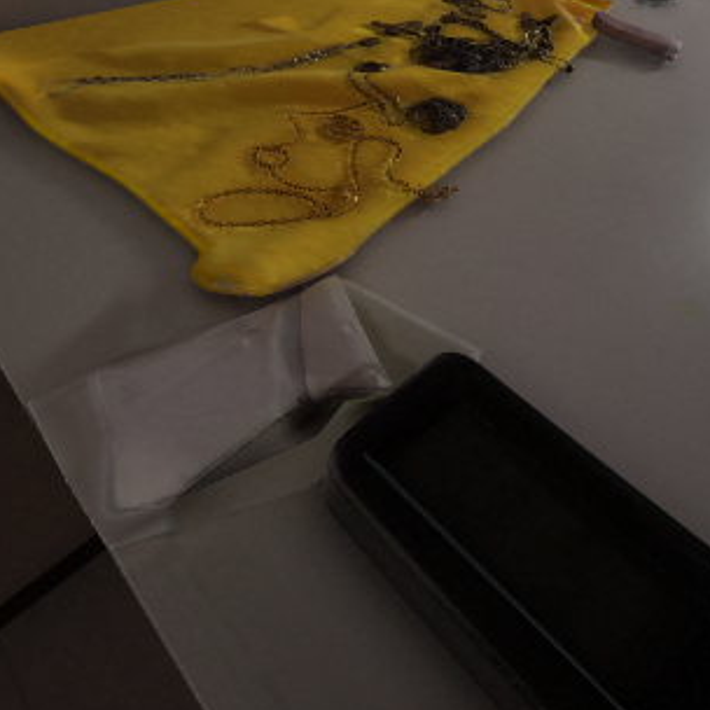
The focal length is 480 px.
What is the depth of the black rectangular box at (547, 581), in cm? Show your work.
Real span ~ 6.2 cm
Edge pixels: (471, 678), (627, 481)
Span in pixels = sqrt((627 - 471)**2 + (678 - 481)**2) = 251 px
Depth = focal length * real span / span in pixels = 480 * 6.2 / 251 = 11.9 cm
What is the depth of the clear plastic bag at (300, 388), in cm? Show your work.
Real span ~ 13.8 cm
Edge pixels: (67, 480), (446, 331)
Span in pixels = sqrt((446 - 67)**2 + (480 - 331)**2) = 407 px
Depth = focal length * real span / span in pixels = 480 * 13.8 / 407 = 16.3 cm
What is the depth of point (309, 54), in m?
0.270
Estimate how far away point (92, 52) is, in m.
0.270
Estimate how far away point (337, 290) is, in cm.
18.3
